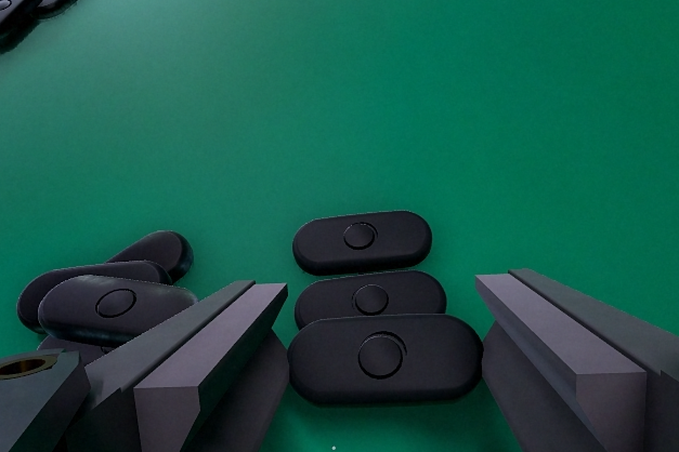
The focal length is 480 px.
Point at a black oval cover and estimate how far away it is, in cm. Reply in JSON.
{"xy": [456, 371], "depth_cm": 10.3}
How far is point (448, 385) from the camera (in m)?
0.101
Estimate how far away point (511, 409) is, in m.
0.081
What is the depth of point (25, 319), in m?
0.138
